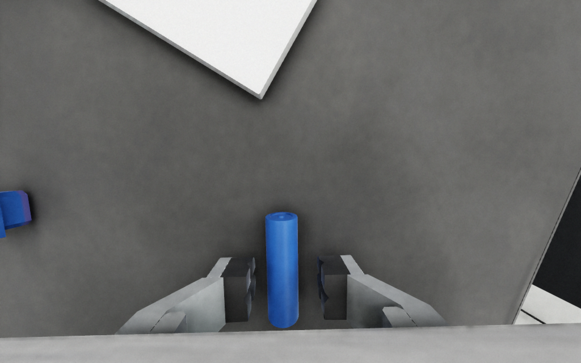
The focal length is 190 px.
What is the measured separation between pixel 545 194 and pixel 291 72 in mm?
145

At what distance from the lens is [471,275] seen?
10.3cm

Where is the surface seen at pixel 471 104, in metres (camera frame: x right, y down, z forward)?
(0.089, -0.038, 0.093)

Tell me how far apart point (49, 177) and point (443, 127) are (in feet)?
0.644

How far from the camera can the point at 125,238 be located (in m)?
0.096

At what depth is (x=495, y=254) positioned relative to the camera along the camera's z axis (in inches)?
4.00

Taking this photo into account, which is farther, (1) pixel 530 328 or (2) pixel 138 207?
(2) pixel 138 207

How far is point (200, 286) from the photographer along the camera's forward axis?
6.2 cm

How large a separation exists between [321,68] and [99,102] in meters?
0.107

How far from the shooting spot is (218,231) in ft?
0.318

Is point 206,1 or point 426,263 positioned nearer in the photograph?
point 206,1

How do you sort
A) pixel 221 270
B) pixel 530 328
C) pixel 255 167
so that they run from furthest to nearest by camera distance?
pixel 255 167 > pixel 221 270 > pixel 530 328

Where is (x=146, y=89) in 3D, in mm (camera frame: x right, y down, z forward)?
(-68, -44, 89)

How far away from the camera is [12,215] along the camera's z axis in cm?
8.6

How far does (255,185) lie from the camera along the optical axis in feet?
0.311

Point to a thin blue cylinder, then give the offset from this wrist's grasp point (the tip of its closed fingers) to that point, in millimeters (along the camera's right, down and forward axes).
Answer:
(280, 273), offset (-3, -1, -6)

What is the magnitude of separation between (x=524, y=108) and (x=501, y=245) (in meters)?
0.071

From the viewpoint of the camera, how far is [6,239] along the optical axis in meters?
0.095
